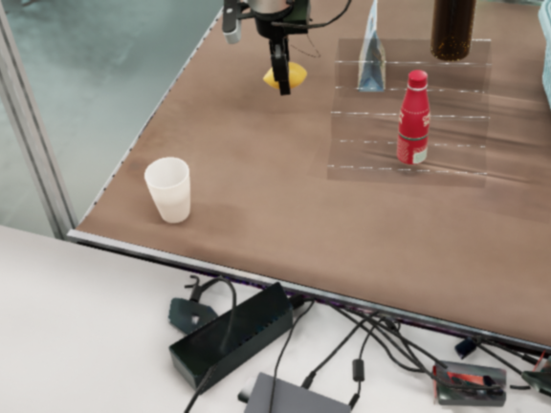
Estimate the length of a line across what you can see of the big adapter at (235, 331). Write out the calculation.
Real span ≈ 20.9 cm
Opposite edges: (180, 373), (286, 295)
Span in the image = sqrt((286 - 180)^2 + (373 - 295)^2) = 132 px
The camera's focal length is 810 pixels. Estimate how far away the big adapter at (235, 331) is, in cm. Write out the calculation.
Distance = focal length * real span / span in the image = 810 * 20.9 / 132 = 128.2 cm
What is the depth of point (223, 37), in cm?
190.9
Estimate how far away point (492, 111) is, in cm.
161.5
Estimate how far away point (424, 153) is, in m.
1.48
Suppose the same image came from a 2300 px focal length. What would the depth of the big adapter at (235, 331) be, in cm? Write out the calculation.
Distance = focal length * real span / span in the image = 2300 * 20.9 / 132 = 364.2 cm
